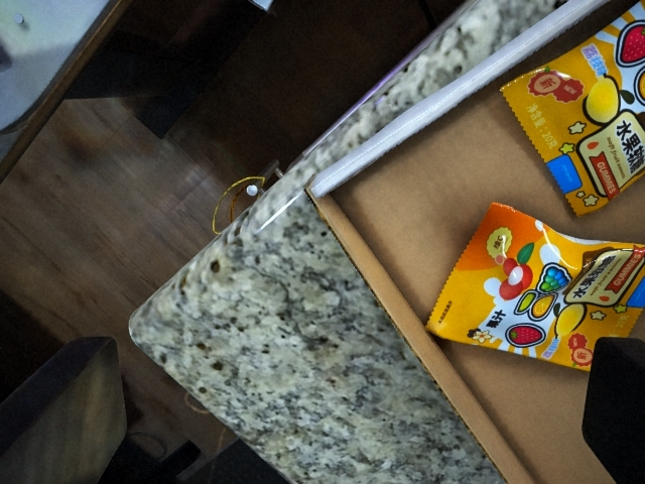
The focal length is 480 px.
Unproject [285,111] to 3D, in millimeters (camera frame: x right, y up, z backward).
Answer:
(-83, 295, -1096)

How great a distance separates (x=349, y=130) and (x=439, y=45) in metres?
0.07

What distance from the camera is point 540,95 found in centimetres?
24.3

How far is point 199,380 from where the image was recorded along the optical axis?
1.053 ft

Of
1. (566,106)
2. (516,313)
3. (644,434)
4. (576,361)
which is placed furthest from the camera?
(576,361)

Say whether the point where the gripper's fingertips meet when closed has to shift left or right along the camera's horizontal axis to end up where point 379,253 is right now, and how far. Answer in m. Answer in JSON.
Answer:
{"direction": "right", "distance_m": 0.028}

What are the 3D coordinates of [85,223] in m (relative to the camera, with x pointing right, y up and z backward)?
(-0.584, 0.046, -1.194)

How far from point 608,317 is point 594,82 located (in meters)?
0.13

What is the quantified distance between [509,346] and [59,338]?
4.288 ft

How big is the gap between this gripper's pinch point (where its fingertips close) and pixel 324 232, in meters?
0.19

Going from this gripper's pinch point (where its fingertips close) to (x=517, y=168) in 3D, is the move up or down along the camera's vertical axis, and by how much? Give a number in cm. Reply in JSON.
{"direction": "up", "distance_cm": 6.4}

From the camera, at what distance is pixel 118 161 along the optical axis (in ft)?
3.75

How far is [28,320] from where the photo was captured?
1281 millimetres

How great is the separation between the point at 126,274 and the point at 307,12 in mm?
764

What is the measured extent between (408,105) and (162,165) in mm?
982

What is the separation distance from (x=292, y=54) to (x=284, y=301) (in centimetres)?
88.0

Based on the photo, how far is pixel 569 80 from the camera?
9.20 inches

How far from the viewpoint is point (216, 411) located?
32.8cm

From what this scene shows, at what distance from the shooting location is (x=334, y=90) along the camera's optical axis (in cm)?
107.8

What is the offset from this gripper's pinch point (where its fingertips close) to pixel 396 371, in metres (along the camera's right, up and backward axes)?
(0.042, -0.060, -0.211)

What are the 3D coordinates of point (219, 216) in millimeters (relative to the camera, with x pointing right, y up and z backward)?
(-250, 62, -1176)

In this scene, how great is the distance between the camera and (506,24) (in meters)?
0.25

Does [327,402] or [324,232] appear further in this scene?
[327,402]

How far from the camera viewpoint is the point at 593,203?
0.27 m

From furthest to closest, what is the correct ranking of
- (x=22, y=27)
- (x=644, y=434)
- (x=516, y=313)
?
1. (x=22, y=27)
2. (x=516, y=313)
3. (x=644, y=434)

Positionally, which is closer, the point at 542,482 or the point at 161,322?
the point at 161,322
